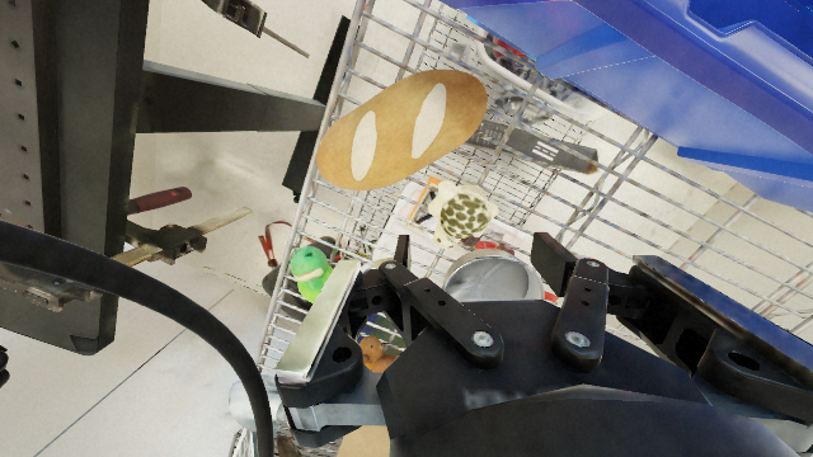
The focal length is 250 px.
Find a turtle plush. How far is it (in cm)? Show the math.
Pixel: (460, 207)
Endpoints: (434, 234), (481, 187)
Span in pixels = sqrt((481 - 434)^2 + (234 - 187)^2) = 66 px
Physical span ≈ 6.0 cm
Depth = focal length * physical span / span in pixels = 250 * 6.0 / 66 = 22.7 cm
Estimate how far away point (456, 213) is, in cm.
20.9
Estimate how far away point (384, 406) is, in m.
0.066
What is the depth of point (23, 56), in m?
0.171
